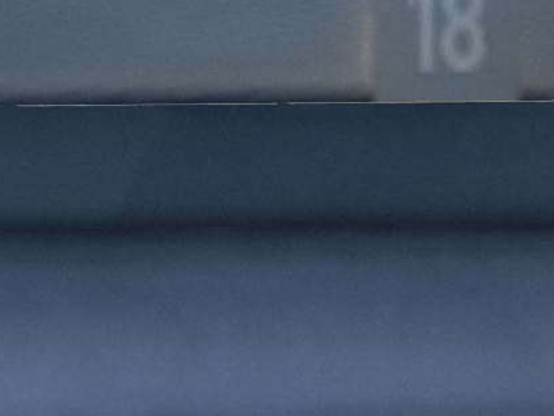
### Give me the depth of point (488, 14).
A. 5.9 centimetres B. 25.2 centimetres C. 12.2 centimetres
C.

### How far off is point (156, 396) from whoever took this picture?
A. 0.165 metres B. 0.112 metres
A.

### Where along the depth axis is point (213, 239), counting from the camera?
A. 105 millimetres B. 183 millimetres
B.

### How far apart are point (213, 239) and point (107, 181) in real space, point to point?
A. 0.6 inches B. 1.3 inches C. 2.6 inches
A.

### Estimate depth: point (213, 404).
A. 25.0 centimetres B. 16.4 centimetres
B.

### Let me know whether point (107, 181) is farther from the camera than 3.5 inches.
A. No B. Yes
B.

